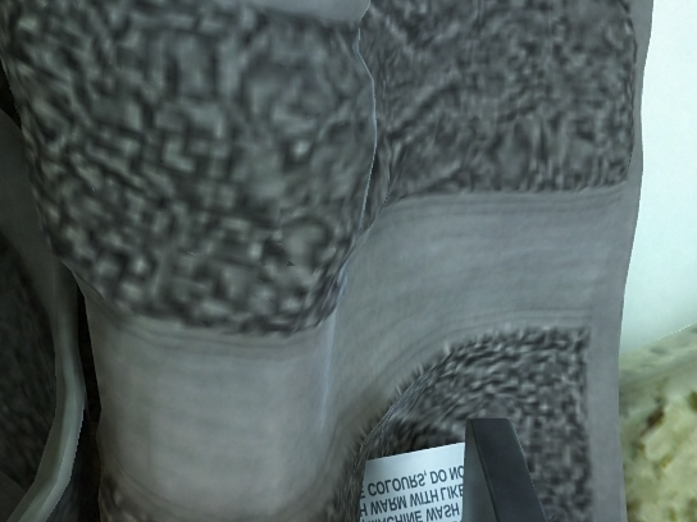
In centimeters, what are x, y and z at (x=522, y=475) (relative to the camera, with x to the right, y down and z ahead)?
(2.3, 2.8, 18.7)

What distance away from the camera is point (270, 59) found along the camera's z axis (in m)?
0.154

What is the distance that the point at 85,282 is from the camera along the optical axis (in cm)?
16.6

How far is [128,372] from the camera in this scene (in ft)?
0.564

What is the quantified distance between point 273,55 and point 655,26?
0.759 ft

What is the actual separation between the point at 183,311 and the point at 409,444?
0.109 m

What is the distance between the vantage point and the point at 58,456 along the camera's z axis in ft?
0.593

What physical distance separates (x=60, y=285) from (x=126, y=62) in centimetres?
4.6

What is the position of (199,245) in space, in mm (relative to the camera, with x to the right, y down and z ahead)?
(-17, -2, 161)

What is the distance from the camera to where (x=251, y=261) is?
0.529 ft

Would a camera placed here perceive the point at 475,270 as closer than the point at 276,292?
No

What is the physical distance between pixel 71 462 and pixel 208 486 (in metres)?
0.019

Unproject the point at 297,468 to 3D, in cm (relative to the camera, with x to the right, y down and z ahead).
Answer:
(-0.7, 2.8, 18.6)

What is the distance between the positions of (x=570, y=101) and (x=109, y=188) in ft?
0.374

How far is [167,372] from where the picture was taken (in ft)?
0.558

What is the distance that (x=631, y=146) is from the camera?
0.259 meters

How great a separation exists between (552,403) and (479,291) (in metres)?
0.031

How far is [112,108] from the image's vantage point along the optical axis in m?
0.153

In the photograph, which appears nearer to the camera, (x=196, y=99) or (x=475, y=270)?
(x=196, y=99)

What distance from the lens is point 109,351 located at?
0.566ft
